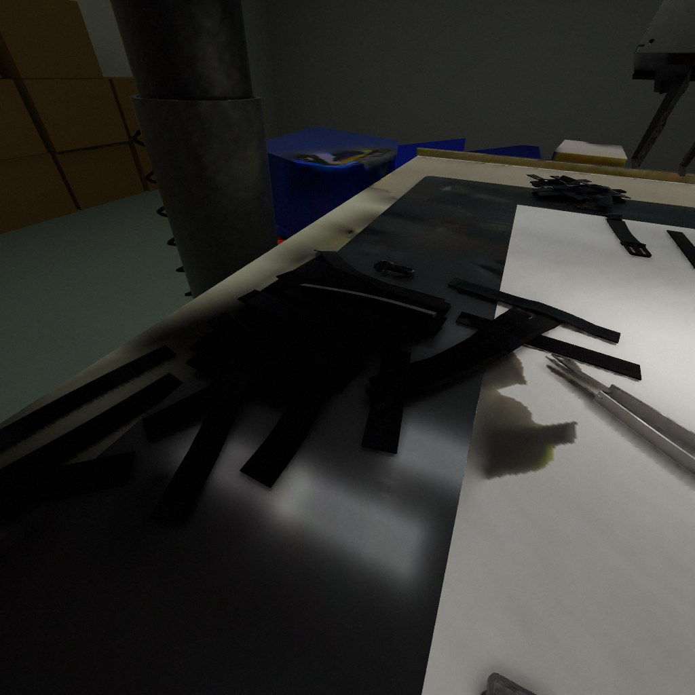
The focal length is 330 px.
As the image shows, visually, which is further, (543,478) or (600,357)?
(600,357)

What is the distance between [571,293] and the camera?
306 millimetres

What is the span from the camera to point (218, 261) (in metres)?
0.487

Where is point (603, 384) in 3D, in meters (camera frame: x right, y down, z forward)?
(0.160, 0.023, 0.209)

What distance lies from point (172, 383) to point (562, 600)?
0.229 m

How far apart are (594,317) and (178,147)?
0.471m

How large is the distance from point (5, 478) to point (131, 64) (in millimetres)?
439

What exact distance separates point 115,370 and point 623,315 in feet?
1.295

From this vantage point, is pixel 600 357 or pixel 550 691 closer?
pixel 550 691

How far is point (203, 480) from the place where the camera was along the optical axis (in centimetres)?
15.7

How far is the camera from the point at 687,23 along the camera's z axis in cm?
32.0

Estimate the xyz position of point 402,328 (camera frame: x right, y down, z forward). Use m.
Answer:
(0.039, -0.013, 0.237)

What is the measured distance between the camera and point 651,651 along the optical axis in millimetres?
116

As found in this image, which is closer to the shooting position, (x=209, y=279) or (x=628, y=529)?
(x=628, y=529)

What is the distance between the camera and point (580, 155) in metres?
0.889

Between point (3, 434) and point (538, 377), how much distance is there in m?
0.321

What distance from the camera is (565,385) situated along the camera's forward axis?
0.215 metres

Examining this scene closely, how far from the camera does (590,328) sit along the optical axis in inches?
10.20

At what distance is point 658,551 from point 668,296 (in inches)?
10.49

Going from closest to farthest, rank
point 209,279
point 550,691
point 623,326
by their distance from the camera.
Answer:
point 550,691 → point 623,326 → point 209,279

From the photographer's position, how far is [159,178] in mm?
434

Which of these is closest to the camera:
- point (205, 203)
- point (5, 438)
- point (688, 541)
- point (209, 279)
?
point (688, 541)

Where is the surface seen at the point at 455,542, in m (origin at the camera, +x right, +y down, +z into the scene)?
(0.046, 0.082, 0.141)
